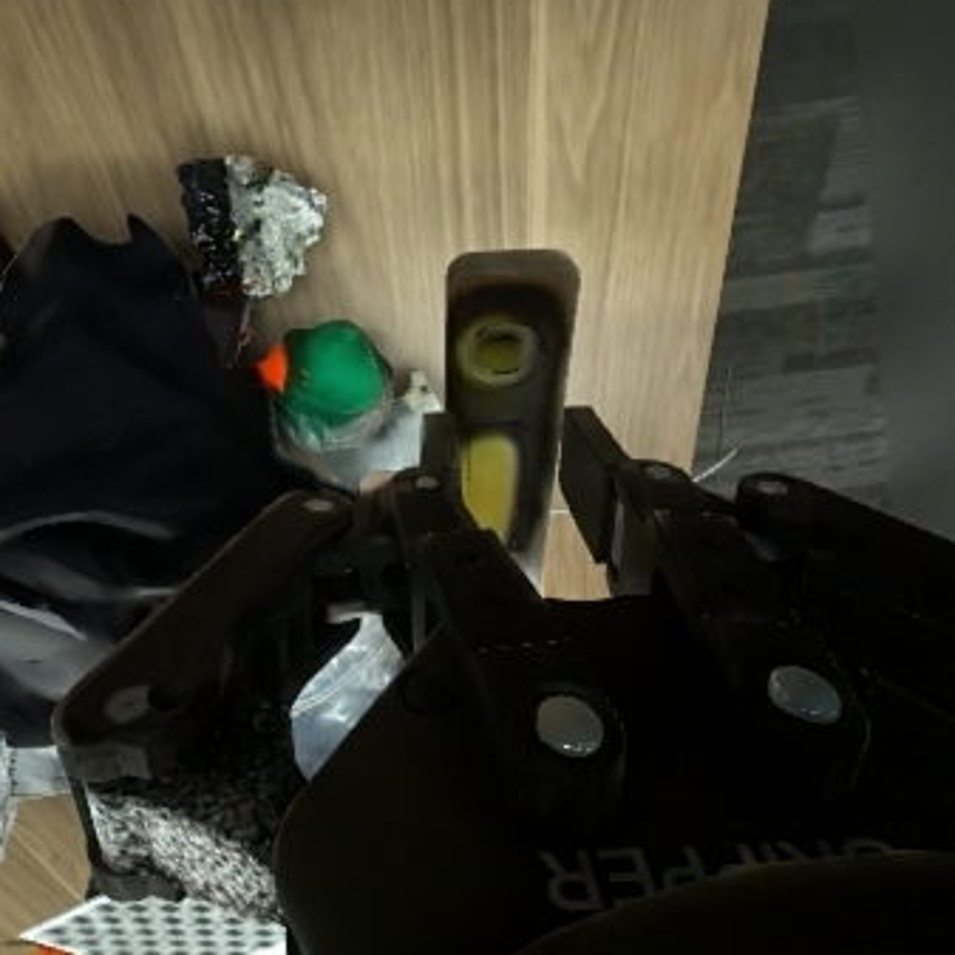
Question: Quick one: depth of the green toy at (310, 364)? Give it in cm. Tell me briefly.
Answer: That's 40 centimeters.

Question: To grasp the green toy at (310, 364), what opening width is needed? Give it in cm. Tell me briefly.
Answer: Around 7 centimeters across.

